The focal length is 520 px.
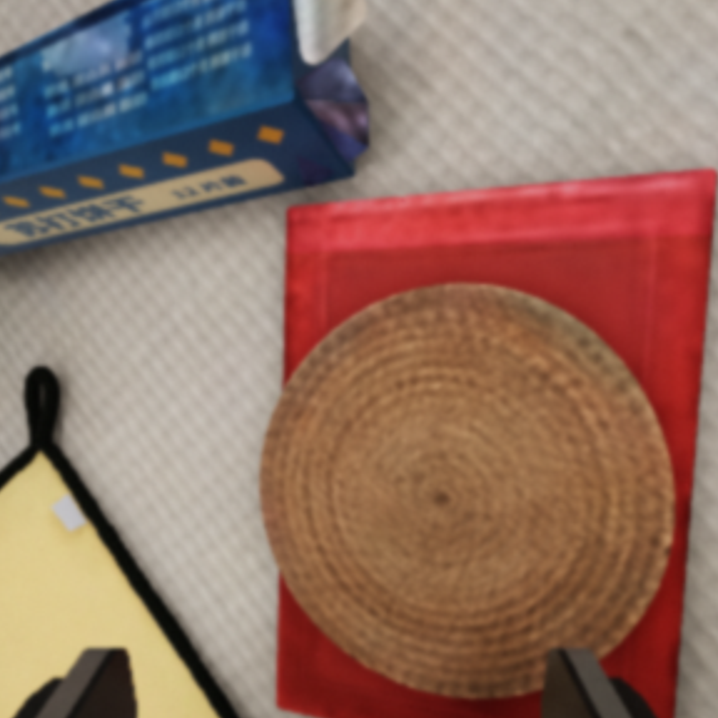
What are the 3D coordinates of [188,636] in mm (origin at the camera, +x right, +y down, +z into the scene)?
(-84, 138, 239)

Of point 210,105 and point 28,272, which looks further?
point 28,272

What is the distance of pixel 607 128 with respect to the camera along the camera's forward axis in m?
0.202

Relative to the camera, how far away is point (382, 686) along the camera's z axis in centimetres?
19.9

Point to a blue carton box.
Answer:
[178,51]

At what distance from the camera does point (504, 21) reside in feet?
0.715

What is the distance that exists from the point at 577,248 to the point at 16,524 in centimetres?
30.2

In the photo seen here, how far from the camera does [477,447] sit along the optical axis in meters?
0.191

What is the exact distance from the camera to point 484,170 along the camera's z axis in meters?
0.215

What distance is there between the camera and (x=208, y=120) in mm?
188

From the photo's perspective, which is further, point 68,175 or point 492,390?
point 68,175

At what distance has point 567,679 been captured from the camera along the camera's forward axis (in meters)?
0.089

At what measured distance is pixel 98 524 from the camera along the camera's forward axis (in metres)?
0.253

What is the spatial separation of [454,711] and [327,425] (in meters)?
0.125

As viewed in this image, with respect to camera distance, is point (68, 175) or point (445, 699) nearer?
point (445, 699)

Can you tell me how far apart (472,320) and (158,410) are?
0.156m

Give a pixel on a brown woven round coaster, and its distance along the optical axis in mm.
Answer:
(457, 405), 195 mm

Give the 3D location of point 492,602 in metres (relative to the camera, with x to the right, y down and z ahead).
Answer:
(0.050, 0.092, 0.183)

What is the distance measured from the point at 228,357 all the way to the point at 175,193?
72 mm

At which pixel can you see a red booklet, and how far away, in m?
[619,268], 0.188 m
